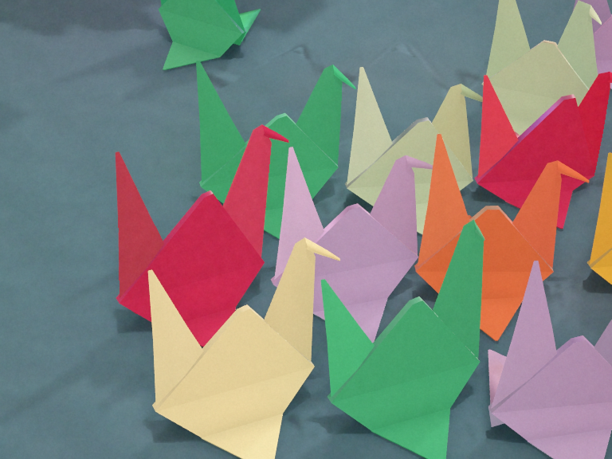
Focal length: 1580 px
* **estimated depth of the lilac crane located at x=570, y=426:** 37.4cm
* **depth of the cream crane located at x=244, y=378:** 37.6cm
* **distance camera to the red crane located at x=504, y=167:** 45.8cm
